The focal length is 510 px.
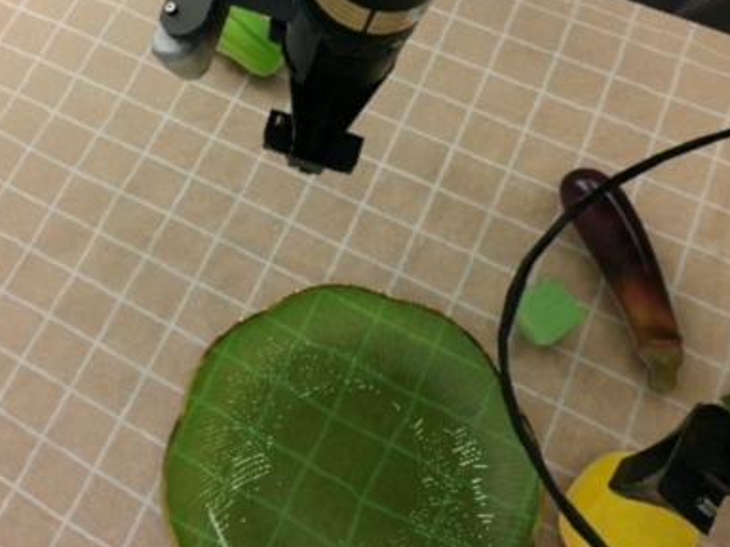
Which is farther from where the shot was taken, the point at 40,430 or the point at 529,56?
the point at 529,56

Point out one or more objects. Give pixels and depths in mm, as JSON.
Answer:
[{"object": "green cube block", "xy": [559, 308], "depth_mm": 390}, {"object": "purple eggplant", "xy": [647, 310], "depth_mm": 397}]

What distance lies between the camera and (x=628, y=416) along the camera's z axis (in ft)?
1.372

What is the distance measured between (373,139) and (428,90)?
0.219 feet

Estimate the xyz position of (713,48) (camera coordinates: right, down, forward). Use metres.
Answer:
(0.294, -0.197, 0.466)

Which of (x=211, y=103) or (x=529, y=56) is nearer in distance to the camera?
(x=211, y=103)

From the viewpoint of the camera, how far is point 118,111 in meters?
0.417

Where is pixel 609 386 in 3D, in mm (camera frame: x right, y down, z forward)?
(172, 77, 420)

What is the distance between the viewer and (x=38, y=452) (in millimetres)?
380

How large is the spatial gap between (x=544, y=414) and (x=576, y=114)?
242mm

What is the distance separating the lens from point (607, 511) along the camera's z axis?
35.7 centimetres

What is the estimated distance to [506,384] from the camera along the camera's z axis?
0.210 m

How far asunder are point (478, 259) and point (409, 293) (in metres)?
0.061

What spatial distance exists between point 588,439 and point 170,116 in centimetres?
41.2

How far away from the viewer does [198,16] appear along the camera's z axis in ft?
0.683

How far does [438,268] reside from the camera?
42.2 cm

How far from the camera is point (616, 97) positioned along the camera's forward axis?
453mm
